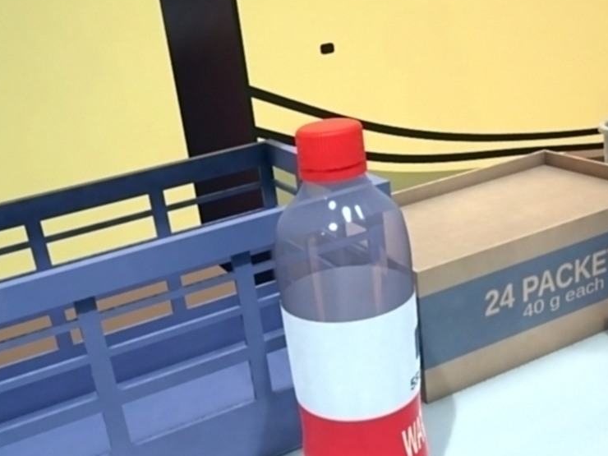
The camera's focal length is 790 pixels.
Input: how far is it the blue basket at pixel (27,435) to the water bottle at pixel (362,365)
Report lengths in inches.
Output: The estimated distance from the water bottle at pixel (362,365) to the blue basket at pixel (27,435) is 6.7in.
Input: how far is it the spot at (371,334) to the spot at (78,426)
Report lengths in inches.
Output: The estimated distance from the spot at (78,426) to the spot at (371,334) is 10.0in.
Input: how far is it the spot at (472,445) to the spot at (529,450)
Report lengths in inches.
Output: The estimated distance from the spot at (529,450) to the spot at (472,445) is 1.2in.
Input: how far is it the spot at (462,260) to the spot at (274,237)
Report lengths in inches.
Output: The estimated distance from the spot at (274,237) to the spot at (462,260) is 4.9in.
